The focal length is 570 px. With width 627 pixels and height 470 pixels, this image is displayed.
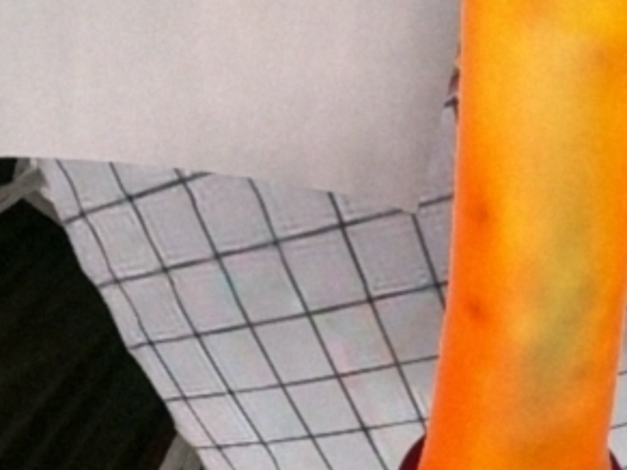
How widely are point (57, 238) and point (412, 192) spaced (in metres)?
0.993

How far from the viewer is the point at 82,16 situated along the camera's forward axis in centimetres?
13.4

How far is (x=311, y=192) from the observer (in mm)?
296

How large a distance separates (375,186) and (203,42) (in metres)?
0.055

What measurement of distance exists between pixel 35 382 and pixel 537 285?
83.2 centimetres

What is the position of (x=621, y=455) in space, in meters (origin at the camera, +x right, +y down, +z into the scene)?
(0.204, 0.161, 0.337)

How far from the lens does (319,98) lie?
0.433ft

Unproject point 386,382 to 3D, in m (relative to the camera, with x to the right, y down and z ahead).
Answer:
(0.042, 0.090, 0.341)

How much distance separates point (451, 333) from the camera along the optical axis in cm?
7.7

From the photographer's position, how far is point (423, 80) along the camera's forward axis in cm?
12.4

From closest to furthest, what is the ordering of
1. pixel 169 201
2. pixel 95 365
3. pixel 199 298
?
pixel 169 201 → pixel 199 298 → pixel 95 365

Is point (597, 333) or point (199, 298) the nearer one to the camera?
point (597, 333)

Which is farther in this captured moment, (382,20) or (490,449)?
(382,20)

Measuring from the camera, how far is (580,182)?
0.056 meters

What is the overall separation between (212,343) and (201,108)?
0.240 meters

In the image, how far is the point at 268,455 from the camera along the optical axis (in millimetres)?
395

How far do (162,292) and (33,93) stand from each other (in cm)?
21.5

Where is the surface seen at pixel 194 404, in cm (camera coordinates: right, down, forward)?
(-8.6, 11.7, 38.6)

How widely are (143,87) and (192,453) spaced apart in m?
0.756

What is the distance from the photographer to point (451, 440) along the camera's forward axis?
0.262 ft

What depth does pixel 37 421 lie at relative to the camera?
0.701 m

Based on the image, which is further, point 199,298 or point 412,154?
point 199,298

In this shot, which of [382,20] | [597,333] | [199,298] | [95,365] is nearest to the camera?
[597,333]
